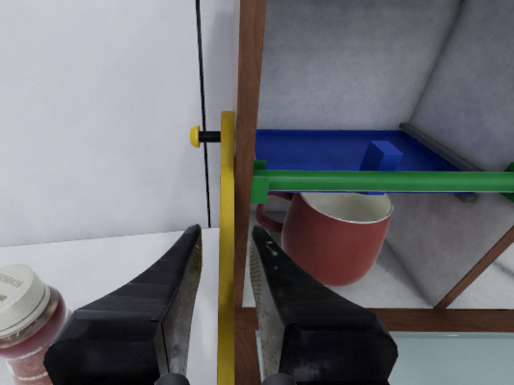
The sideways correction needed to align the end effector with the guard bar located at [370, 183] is 8.6 cm right.
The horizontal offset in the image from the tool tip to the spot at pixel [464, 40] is 19.1 cm right.
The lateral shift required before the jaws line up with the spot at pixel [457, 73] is 19.1 cm right.
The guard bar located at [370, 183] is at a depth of 14.7 cm.
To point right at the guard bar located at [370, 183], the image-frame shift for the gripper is up.
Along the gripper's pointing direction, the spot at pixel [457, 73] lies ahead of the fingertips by 12.3 cm.
